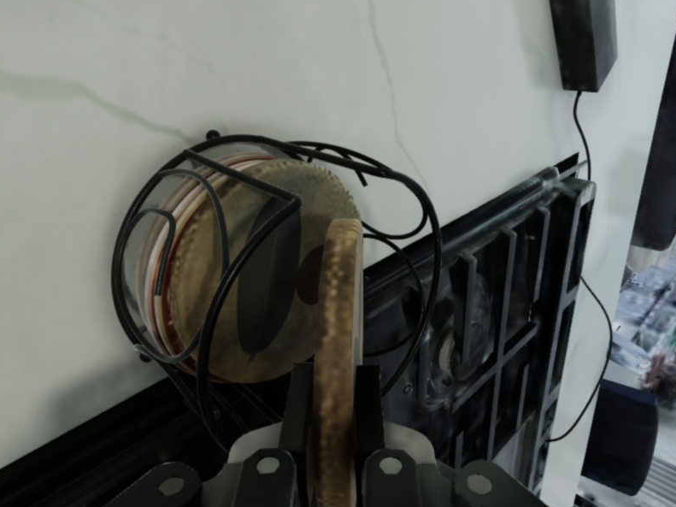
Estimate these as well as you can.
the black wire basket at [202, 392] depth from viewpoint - 15.2 centimetres
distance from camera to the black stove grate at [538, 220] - 44.6 centimetres
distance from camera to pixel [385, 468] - 11.1 centimetres
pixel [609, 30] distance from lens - 42.6 centimetres
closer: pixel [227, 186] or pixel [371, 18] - pixel [227, 186]
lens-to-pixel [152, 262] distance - 19.4 centimetres
